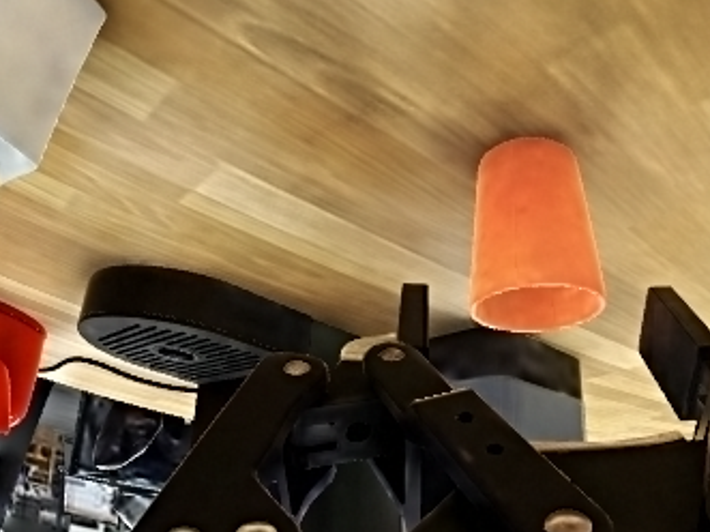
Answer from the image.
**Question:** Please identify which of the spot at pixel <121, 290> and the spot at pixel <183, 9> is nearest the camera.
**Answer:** spot at pixel <183, 9>

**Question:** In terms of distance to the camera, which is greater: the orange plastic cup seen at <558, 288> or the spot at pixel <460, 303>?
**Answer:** spot at pixel <460, 303>

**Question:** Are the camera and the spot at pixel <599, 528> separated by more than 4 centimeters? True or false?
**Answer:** true

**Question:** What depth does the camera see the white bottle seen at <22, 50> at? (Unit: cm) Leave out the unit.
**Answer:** 11.9

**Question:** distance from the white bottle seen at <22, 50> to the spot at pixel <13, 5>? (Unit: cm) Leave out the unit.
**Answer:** 1.1

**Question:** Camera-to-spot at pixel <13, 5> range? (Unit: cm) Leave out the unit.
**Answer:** 11.6

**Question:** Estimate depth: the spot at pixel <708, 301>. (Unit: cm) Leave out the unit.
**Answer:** 29.6

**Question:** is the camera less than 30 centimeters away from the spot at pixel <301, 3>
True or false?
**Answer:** true

